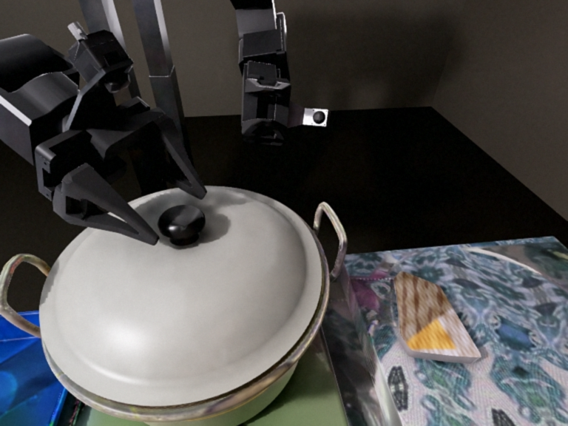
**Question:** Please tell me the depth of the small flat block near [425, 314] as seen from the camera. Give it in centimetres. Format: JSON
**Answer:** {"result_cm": 40.9}

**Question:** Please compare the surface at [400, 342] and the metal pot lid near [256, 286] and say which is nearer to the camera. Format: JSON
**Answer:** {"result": "metal pot lid near [256, 286]"}

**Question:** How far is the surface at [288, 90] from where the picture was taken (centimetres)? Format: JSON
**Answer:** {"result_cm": 46.7}

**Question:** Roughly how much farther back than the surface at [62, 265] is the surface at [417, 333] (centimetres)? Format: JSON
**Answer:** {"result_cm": 6.9}

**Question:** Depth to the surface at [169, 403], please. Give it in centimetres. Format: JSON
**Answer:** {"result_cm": 22.8}

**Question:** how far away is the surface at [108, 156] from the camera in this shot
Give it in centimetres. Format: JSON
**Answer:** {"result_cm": 26.3}

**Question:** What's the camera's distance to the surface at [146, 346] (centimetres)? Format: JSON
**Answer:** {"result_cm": 23.9}

